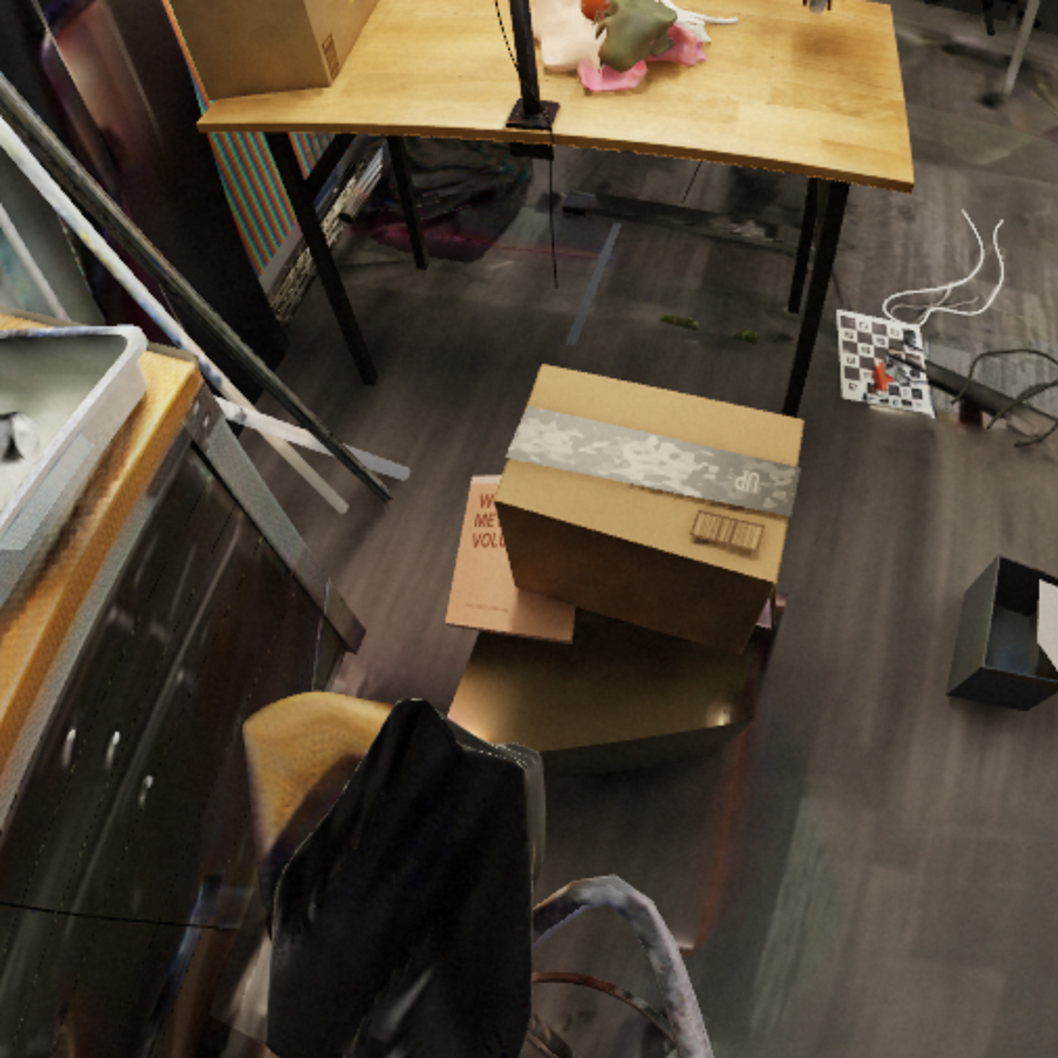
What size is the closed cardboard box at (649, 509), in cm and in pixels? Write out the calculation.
Physical span ≈ 32.7 cm
Endpoints: (501, 477), (783, 539)
Span in the image = √((783 − 501)² + (539 − 477)²) = 289 px
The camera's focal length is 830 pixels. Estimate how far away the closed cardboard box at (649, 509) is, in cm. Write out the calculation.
Depth = focal length × physical span / span in the image = 830 × 32.7 / 289 = 93.9 cm
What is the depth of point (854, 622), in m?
1.652
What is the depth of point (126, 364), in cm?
77.0
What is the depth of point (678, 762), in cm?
152.7
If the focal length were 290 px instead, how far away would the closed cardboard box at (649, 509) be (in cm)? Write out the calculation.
Depth = focal length × physical span / span in the image = 290 × 32.7 / 289 = 32.8 cm
